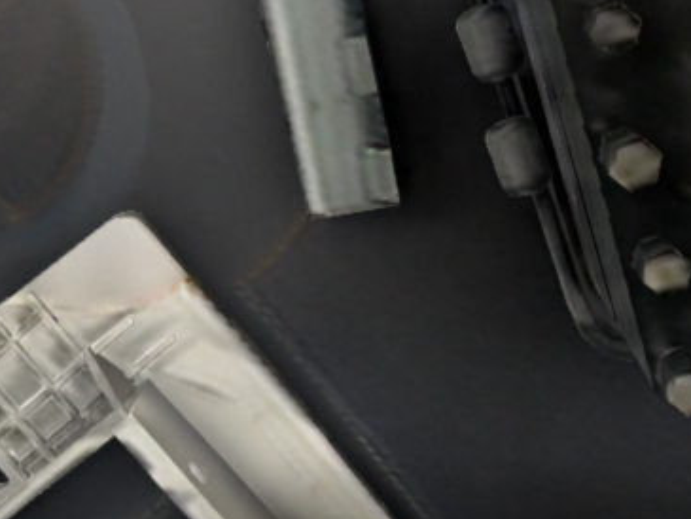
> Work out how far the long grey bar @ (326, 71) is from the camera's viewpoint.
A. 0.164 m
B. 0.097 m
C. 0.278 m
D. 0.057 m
A
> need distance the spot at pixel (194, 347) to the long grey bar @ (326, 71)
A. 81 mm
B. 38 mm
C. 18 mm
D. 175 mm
B
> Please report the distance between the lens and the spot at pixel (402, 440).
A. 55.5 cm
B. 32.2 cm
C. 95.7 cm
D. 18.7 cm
D
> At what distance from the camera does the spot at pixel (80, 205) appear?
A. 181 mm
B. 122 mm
A
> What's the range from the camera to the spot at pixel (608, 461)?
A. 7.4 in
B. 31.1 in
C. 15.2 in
A
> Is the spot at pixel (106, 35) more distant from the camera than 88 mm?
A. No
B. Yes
B
